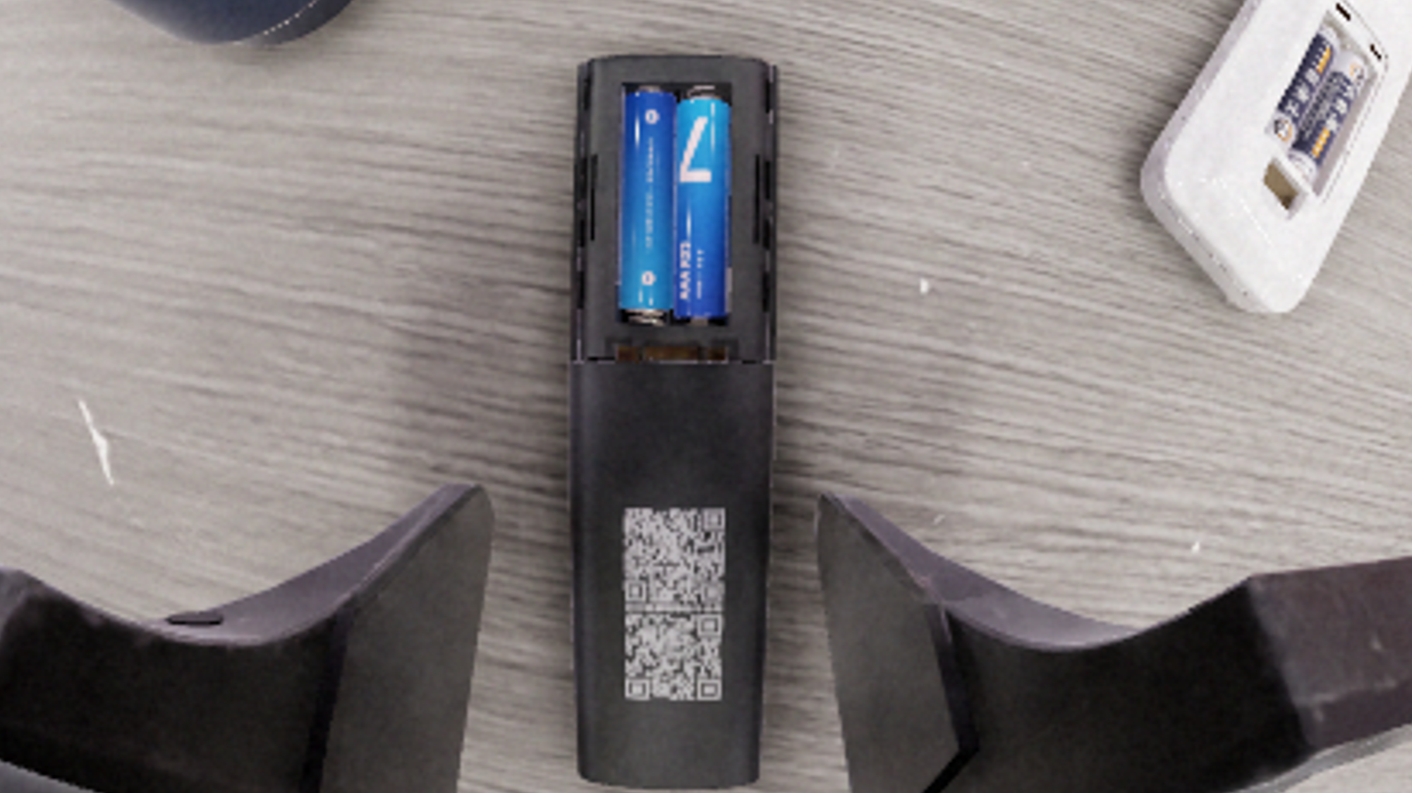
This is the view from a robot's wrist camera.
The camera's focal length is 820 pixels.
Estimate the black remote control at pixel (681, 688)'s real width, not how big it looks in the image. (Unit: meters) Use a full sentence.

Side to side, the width of the black remote control at pixel (681, 688) is about 0.038 meters.

Along the viewing direction, how far away is the blue battery at pixel (651, 111) (meters)? Use a full sentence.

In camera coordinates, the blue battery at pixel (651, 111) has a depth of 0.149 meters.

Quick check: how far is the blue battery at pixel (651, 111) from the dark battery at pixel (1341, 90) (meters)? Use a full sentence.

The 3D distance between the blue battery at pixel (651, 111) and the dark battery at pixel (1341, 90) comes to 0.163 meters.

